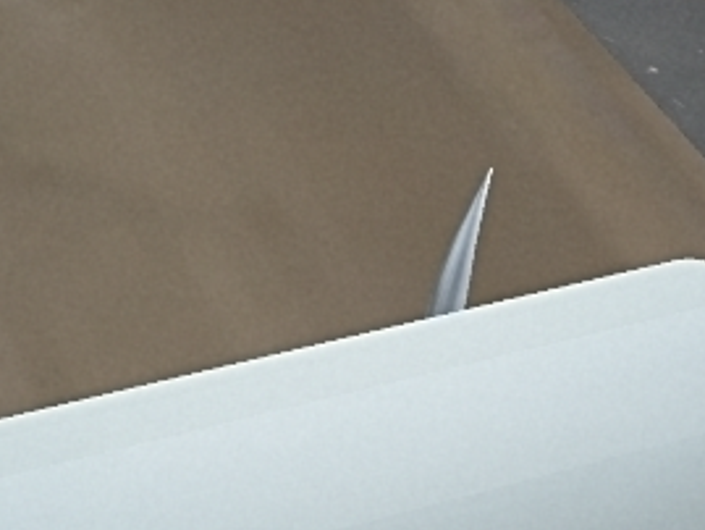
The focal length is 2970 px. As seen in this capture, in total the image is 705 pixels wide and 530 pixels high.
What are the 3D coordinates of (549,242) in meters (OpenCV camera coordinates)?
(0.025, -0.003, 0.377)

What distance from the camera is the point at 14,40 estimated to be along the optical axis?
0.428 metres

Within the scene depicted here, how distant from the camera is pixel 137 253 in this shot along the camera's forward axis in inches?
14.74

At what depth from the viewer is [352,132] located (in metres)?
0.404

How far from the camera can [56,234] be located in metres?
0.378

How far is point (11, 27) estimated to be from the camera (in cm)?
43.2

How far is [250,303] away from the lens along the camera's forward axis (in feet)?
1.193

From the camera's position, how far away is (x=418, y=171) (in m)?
0.394

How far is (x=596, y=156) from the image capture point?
39.8 cm

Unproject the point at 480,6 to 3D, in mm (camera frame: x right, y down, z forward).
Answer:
(19, -38, 439)

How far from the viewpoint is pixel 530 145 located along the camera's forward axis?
40.0 centimetres

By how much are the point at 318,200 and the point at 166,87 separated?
0.129 feet

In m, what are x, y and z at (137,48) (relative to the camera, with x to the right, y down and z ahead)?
(-0.031, -0.031, 0.426)

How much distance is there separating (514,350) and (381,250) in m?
0.130
